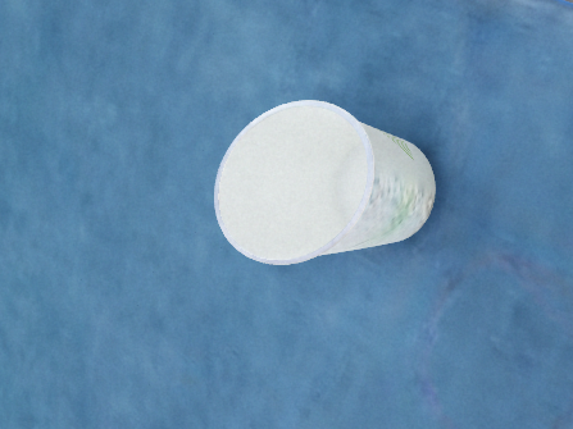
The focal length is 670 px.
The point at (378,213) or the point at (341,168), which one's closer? the point at (378,213)
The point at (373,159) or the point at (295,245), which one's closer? the point at (373,159)
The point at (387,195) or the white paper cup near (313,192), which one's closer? the point at (387,195)
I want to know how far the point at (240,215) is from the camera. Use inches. roughly 11.9 inches
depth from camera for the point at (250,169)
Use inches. roughly 12.0 inches
